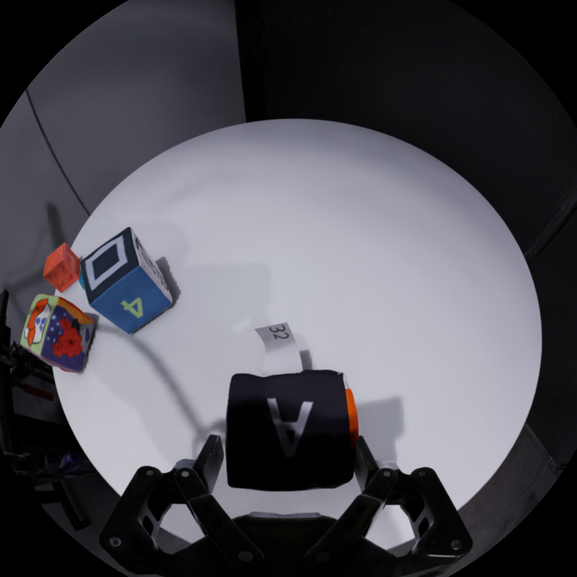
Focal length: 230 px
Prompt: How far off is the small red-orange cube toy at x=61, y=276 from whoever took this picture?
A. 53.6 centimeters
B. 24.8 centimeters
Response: B

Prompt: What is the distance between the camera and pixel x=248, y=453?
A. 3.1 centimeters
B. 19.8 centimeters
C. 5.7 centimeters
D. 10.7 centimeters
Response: D

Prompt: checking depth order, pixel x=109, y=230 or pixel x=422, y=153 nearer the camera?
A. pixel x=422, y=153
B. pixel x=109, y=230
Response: B

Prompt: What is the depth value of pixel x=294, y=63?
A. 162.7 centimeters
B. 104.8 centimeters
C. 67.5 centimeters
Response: C

